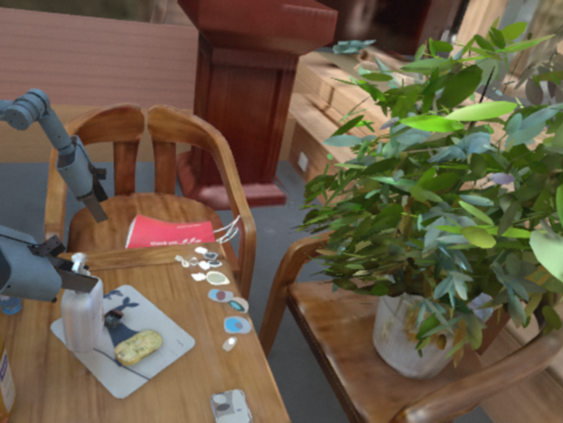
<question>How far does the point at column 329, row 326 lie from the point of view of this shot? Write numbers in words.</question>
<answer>Fifty-four inches.</answer>
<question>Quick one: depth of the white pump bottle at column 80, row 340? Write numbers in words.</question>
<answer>Thirty-two inches.</answer>
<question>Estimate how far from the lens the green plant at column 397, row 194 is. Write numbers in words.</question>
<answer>Forty-three inches.</answer>
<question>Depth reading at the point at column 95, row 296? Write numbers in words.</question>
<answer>Thirty-one inches.</answer>
